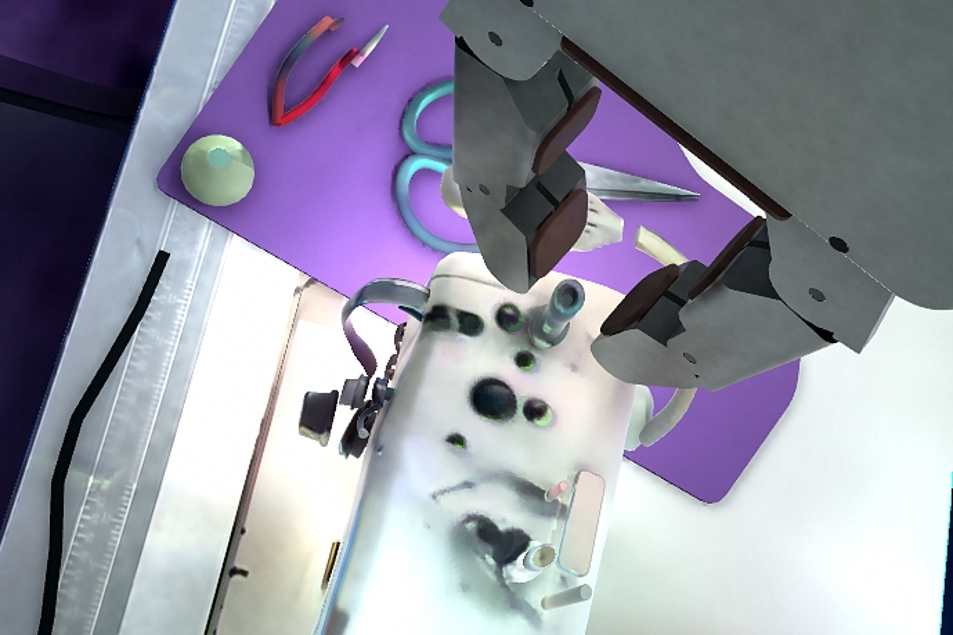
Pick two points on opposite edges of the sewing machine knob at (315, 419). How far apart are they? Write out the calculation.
Physical size ≈ 2.2 cm
Edge pixels: (312, 439), (321, 392)
Size in the image = √((321 − 312)² + (439 − 392)²) = 48 px
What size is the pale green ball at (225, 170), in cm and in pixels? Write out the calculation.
Physical size ≈ 4.1 cm
Edge pixels: (181, 170), (254, 170)
Size in the image = 254 − 181 = 73 px
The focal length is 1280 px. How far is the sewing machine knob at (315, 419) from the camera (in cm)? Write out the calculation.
Depth = focal length × physical size ÷ size in the image = 1280 × 2.2 ÷ 48 = 58.7 cm
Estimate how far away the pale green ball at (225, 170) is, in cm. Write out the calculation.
Depth = focal length × physical size ÷ size in the image = 1280 × 4.1 ÷ 73 = 71.9 cm
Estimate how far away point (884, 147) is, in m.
0.265
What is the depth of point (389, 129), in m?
0.761
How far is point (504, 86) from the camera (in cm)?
35.8
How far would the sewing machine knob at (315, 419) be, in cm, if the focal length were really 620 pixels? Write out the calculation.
Depth = focal length × physical size ÷ size in the image = 620 × 2.2 ÷ 48 = 28.4 cm
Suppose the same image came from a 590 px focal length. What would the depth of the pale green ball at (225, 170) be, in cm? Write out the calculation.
Depth = focal length × physical size ÷ size in the image = 590 × 4.1 ÷ 73 = 33.1 cm
